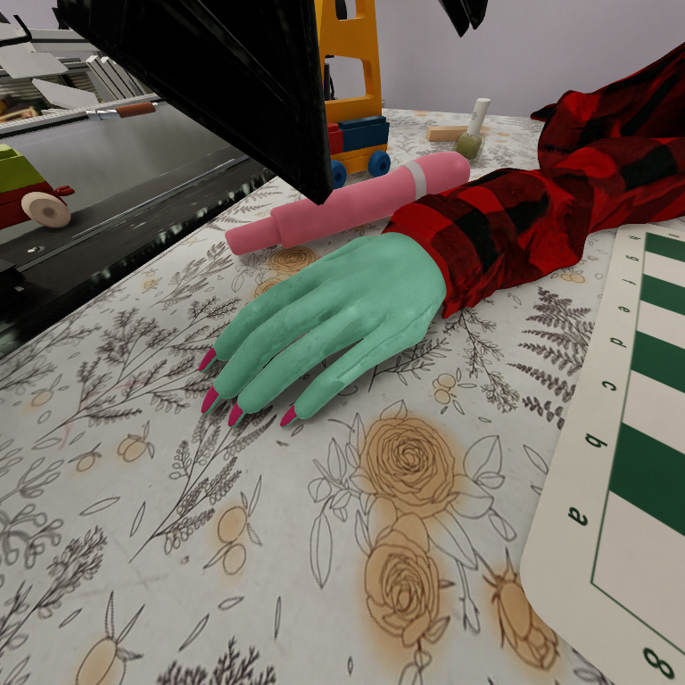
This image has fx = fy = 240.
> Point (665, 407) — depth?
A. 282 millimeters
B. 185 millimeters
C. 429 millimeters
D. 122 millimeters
D.
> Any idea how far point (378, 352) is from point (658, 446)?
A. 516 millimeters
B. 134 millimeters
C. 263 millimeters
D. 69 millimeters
B.
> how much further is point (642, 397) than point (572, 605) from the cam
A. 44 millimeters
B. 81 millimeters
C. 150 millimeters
A.
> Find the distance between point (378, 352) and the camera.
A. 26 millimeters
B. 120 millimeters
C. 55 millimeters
B.
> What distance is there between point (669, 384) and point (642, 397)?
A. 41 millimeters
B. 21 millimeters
B.
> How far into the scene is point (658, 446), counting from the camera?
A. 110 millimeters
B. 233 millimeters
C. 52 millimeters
A.
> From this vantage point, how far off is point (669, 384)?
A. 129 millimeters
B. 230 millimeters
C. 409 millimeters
A.
